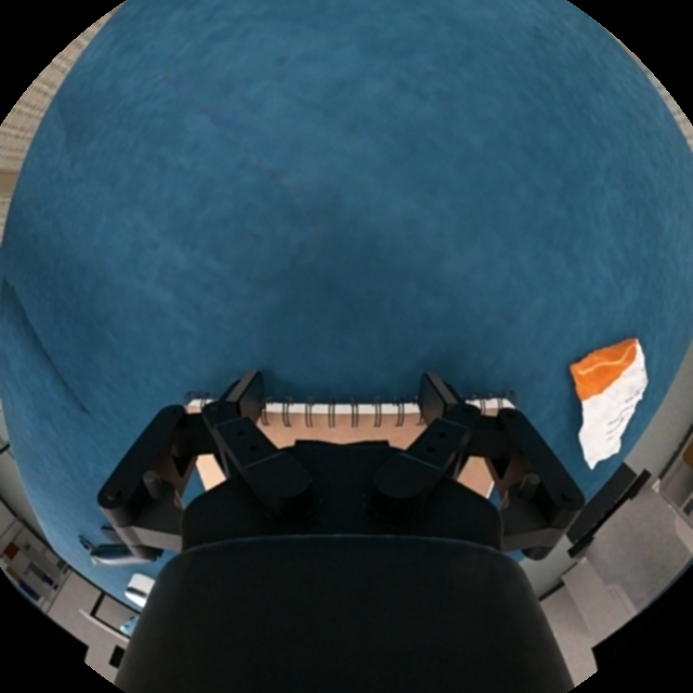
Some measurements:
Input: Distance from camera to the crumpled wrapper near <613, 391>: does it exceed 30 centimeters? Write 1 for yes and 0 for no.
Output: 0
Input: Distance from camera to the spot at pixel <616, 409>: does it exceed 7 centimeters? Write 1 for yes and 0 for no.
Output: 1
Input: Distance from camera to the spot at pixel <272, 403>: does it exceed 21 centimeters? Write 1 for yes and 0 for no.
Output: 0
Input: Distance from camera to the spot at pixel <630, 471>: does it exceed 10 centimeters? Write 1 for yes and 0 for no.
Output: 1
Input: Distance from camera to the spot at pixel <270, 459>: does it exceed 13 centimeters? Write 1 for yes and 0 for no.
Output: 0
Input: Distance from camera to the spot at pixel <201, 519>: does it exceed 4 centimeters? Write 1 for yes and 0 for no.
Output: 1
